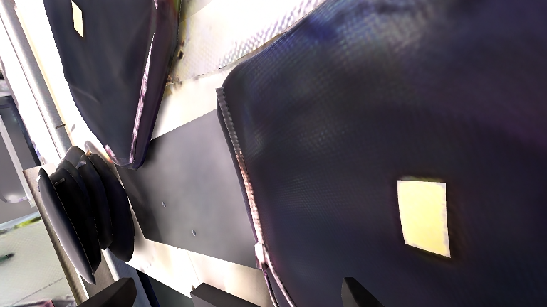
The planar move that aligns the end effector with the point at column 340, row 187 is 45 mm right and 29 mm up.
In the pointing direction, the distance still to close between the jaws and the point at column 277, row 28 is 69 mm.
Compared with the fingertips, the point at column 400, row 77 sits off to the side by 57 mm right.
The forward distance from the fingertips along the gripper's axis to the point at column 340, row 187 is 27 mm.
In the photo, the point at column 277, row 28 is found to the right of the gripper.
